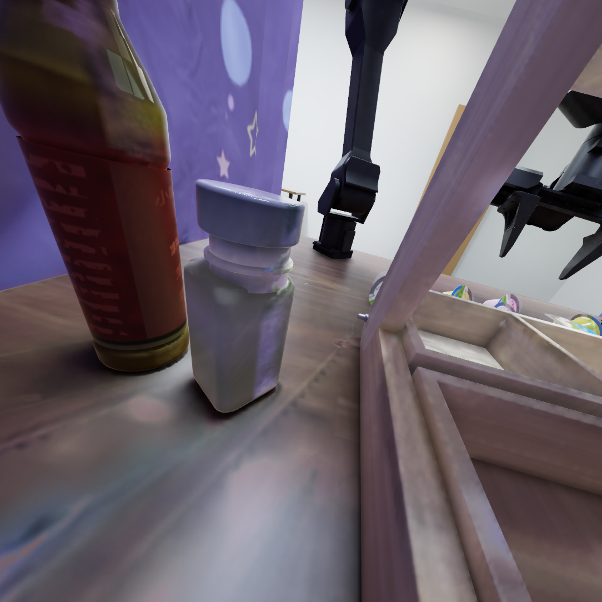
Query: Can you measure the oil bottle located at (49, 21) to the spot at pixel (480, 182)?
Options: 20.1 centimeters | 10.1 centimeters | 14.3 centimeters
Result: 14.3 centimeters
Query: Tell me whether the spot at pixel (480, 182) is closer to the camera than the spot at pixel (146, 359).
Options: No | Yes
Result: Yes
Query: distance camera the glass jar located at (239, 299)
Options: 6.0 centimeters | 4.2 centimeters | 12.2 centimeters | 8.6 centimeters
Result: 8.6 centimeters
Query: So how far is the spot at pixel (246, 420) from the glass jar located at (239, 299)?
Options: 7.2 centimeters | 1.9 centimeters | 3.7 centimeters | 1.0 centimeters
Result: 7.2 centimeters
Query: The oil bottle located at (49, 21) — depth?
Options: 12.3 centimeters | 7.6 centimeters
Result: 7.6 centimeters
Query: The spot at pixel (463, 210) is how far from the spot at pixel (590, 160)?
Options: 7.7 centimeters | 16.2 centimeters | 34.0 centimeters | 3.6 centimeters
Result: 34.0 centimeters
Query: Tell me how far into the scene the spot at pixel (150, 101) sits, measured from the camera.
Options: 9.4 centimeters | 5.5 centimeters
Result: 9.4 centimeters
